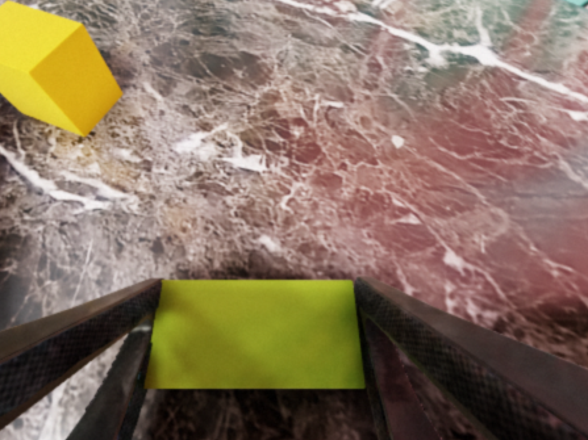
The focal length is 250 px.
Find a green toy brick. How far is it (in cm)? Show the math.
Pixel: (313, 343)
Endpoints: (152, 334), (358, 334)
Span in pixels = 358 - 152 = 206 px
Physical span: about 6.2 cm
Depth = focal length * physical span / span in pixels = 250 * 6.2 / 206 = 7.5 cm
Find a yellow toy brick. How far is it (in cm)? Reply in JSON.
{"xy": [57, 65], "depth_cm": 10.0}
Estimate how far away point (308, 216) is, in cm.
10.8
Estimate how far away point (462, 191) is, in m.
0.112
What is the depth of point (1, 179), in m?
0.113
